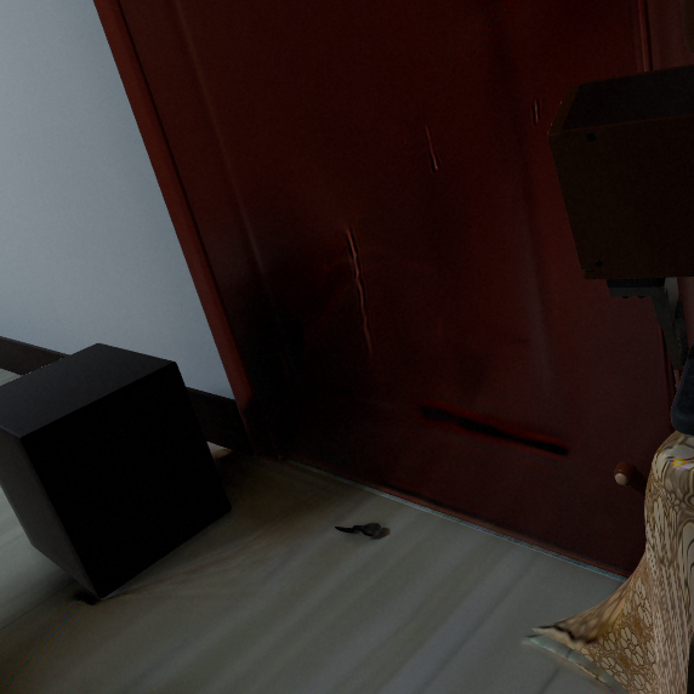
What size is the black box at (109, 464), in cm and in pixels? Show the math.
True span ≈ 41.1 cm
Opposite edges: (55, 361), (159, 559)
Span in pixels = √((159 − 55)² + (559 − 361)²) = 224 px
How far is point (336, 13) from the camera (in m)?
0.836
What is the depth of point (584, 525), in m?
0.943
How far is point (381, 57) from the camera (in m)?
0.821
